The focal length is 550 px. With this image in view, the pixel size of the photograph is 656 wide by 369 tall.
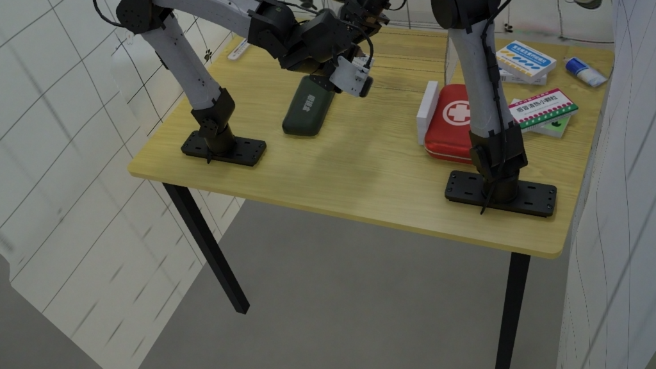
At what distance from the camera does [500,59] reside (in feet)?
4.189

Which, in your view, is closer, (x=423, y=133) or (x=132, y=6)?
(x=132, y=6)

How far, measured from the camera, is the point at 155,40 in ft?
3.412

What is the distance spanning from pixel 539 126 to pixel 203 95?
697 millimetres

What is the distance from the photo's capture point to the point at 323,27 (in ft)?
3.079

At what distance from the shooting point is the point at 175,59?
1072 mm

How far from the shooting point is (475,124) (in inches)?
37.96

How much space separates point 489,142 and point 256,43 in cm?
44.4

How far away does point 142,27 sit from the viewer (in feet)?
3.289

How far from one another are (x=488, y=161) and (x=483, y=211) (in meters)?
0.112

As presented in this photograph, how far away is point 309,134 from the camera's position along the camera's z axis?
49.70 inches

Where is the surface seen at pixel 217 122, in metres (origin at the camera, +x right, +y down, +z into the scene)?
(-0.233, -0.130, 1.162)

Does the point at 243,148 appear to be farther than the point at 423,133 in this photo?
Yes

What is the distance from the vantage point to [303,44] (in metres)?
0.974

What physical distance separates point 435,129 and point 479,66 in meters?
0.259

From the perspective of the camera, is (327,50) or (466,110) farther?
(466,110)

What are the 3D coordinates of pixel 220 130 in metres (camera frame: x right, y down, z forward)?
(-0.231, -0.116, 1.181)
